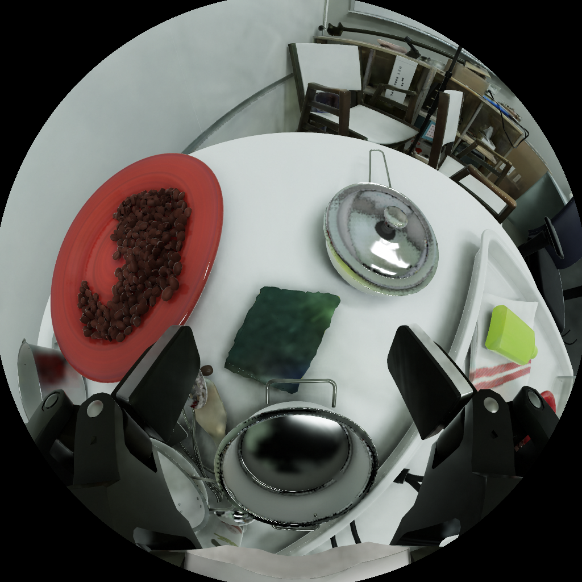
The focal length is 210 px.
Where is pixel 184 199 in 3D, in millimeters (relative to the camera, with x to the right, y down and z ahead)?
(-102, -88, 166)

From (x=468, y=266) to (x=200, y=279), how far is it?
0.26 m

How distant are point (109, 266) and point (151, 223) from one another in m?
0.07

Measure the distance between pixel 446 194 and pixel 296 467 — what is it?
0.34 m

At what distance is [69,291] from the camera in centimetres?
14.0

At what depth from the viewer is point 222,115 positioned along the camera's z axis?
1.565 feet

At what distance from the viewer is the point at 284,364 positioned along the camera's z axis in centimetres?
12.6

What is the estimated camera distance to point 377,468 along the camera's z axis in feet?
0.28

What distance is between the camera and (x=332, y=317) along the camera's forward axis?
151mm

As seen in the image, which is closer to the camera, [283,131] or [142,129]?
[142,129]

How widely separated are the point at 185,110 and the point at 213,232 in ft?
1.73

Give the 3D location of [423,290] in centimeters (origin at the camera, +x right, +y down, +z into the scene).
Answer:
(11.9, -0.1, 15.7)

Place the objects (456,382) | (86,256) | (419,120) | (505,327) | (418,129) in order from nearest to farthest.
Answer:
(456,382)
(505,327)
(86,256)
(418,129)
(419,120)

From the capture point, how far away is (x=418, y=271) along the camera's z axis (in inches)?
5.19

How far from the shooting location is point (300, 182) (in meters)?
0.19

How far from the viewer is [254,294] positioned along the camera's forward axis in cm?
15.5

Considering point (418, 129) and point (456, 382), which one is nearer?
point (456, 382)
